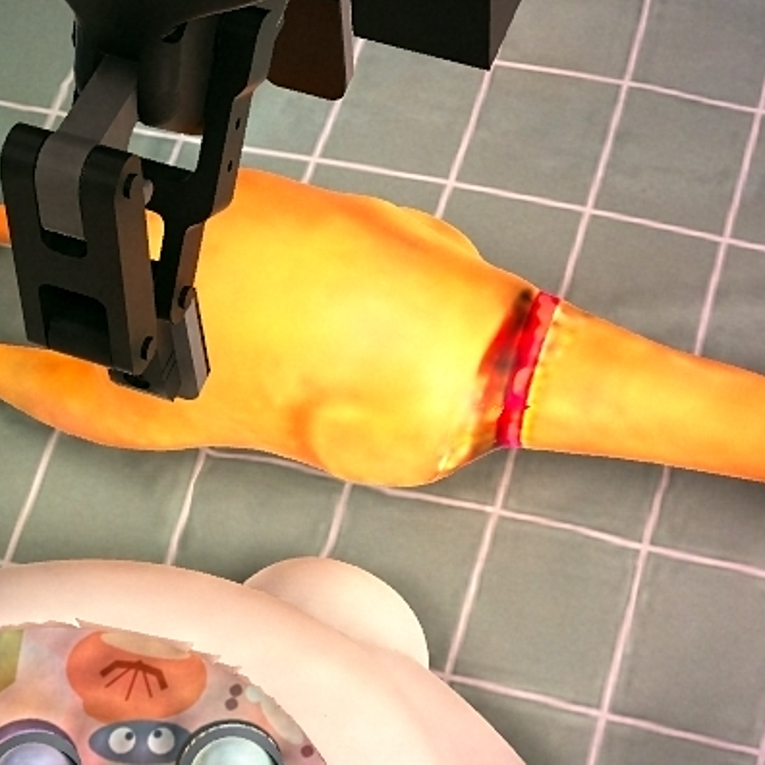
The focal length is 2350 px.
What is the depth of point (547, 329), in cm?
57.8
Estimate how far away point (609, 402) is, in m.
0.57
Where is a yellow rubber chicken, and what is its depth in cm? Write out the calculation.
Location: (391, 379)
Edge pixels: (332, 475), (373, 197)
Span in pixels = √((373 - 332)² + (475 - 197)²) = 281 px
Real span ≈ 7.0 cm
Distance = focal length × real span / span in pixels = 2350 × 7.0 / 281 = 58.5 cm
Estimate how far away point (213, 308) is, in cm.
56.7
